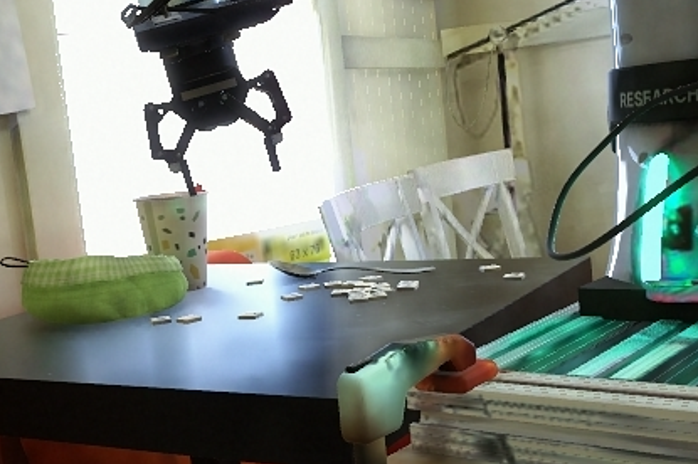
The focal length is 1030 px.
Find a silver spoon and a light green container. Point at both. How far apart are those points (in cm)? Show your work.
Silver spoon: pixel (303, 273), depth ~ 118.9 cm
Light green container: pixel (123, 291), depth ~ 102.3 cm
Gap across the image ~ 18.5 cm
Depth gap = 118.9 - 102.3 = 16.6 cm
Straight-line distance = sqrt(gap across the image**2 + depth gap**2) = sqrt(18.5**2 + 16.6**2) = 24.9 cm
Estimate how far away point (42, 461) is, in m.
1.375
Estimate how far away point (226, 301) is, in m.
1.073
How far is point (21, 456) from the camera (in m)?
1.512
